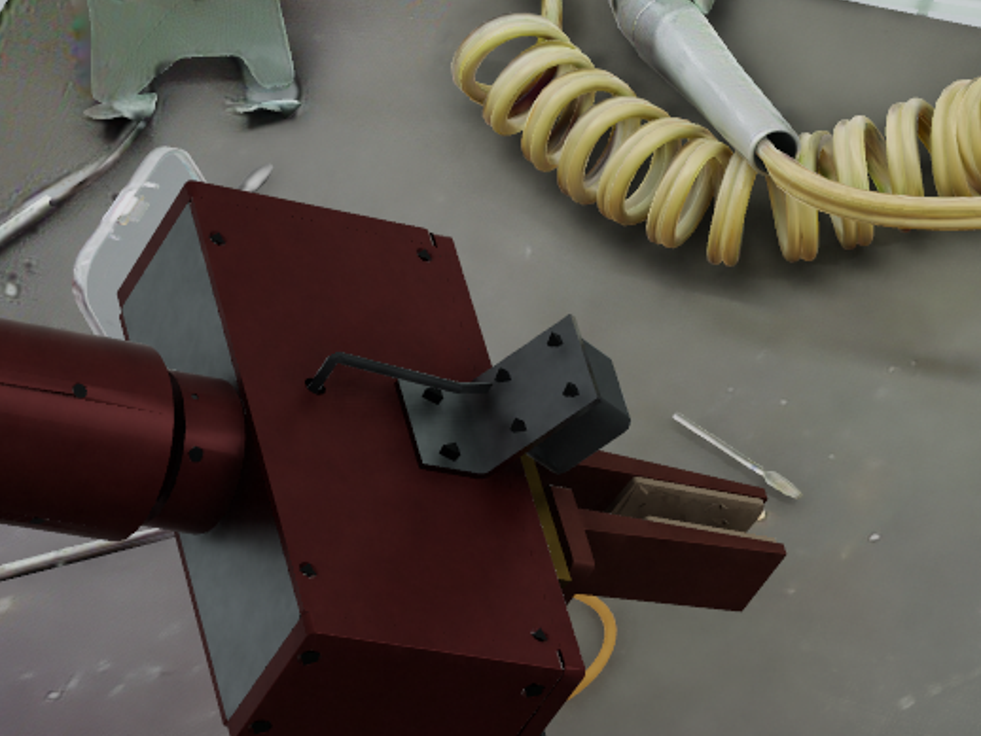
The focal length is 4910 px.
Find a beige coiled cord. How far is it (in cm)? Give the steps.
Pixel: (517, 99)
Opposite edges: (568, 196), (636, 98)
Apparent size = sqrt((636 - 568)^2 + (196 - 98)^2) = 119 px
Actual size: about 3.3 cm
Depth = focal length * actual size / apparent size = 4910 * 3.3 / 119 = 136.2 cm
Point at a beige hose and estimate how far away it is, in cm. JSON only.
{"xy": [945, 214], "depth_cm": 128.5}
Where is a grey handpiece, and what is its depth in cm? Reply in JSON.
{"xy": [690, 38], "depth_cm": 136.4}
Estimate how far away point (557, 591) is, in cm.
115.8
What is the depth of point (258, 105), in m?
1.420
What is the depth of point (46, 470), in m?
1.108
